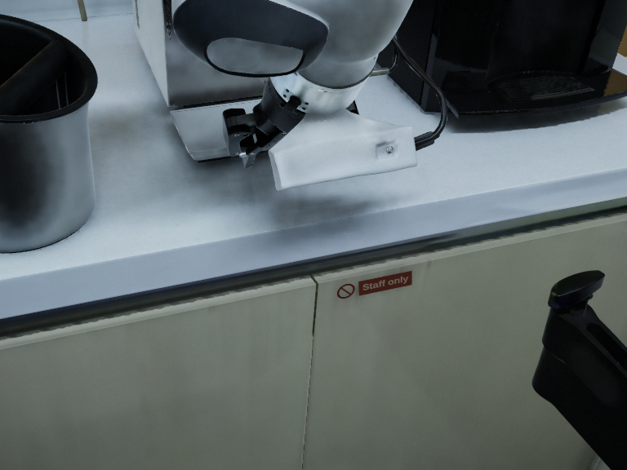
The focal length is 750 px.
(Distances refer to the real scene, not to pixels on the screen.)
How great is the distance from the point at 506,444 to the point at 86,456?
2.194 feet

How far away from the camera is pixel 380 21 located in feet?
1.753

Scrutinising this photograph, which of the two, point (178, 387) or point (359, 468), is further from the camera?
point (359, 468)

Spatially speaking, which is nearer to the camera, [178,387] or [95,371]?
[95,371]

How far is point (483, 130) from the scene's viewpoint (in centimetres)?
92.3

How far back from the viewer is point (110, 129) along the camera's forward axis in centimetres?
87.4

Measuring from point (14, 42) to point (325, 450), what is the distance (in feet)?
2.122

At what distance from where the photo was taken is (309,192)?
0.792m

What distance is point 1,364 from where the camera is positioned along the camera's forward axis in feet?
2.389

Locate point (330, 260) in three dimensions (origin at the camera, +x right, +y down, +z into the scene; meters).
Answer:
(0.019, 0.029, 0.839)

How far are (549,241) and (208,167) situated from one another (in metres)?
0.428

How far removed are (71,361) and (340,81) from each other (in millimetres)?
400

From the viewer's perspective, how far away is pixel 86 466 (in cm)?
86.3

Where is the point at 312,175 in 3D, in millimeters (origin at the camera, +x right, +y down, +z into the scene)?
(-1, -51, 637)

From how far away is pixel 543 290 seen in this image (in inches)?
38.71

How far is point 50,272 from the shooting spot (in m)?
0.670

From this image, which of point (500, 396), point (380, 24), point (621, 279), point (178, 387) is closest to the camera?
point (380, 24)
